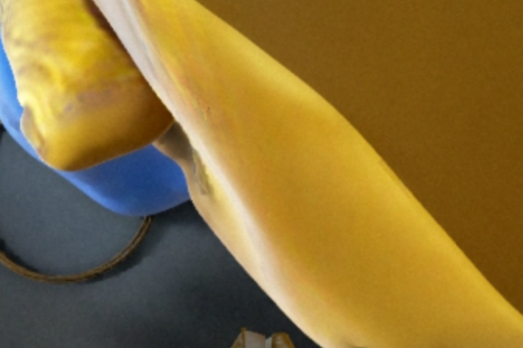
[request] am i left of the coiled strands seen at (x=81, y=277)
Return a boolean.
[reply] false
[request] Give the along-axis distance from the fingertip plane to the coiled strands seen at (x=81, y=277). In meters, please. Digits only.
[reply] 0.204
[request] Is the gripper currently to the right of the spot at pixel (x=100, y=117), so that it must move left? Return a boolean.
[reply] true
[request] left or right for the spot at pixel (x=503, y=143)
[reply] right
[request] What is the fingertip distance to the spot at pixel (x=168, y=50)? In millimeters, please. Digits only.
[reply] 58
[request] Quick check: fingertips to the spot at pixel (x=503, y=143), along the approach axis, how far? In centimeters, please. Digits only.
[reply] 0.6
